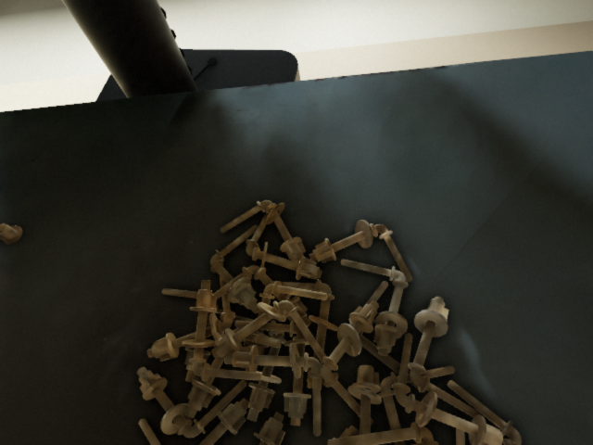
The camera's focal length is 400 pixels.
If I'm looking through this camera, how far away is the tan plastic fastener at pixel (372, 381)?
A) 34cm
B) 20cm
A) 34cm
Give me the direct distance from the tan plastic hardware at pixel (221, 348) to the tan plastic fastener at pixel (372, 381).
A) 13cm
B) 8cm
A) 13cm
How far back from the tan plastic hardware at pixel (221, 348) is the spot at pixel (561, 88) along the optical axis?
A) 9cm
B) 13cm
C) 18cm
B) 13cm
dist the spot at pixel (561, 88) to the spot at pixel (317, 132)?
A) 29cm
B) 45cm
A) 29cm
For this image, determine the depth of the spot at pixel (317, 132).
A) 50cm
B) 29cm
A) 50cm
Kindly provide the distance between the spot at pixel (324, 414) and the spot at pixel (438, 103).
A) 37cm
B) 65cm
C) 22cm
A) 37cm
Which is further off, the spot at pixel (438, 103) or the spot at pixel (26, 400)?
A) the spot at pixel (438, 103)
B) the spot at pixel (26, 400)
A) the spot at pixel (438, 103)
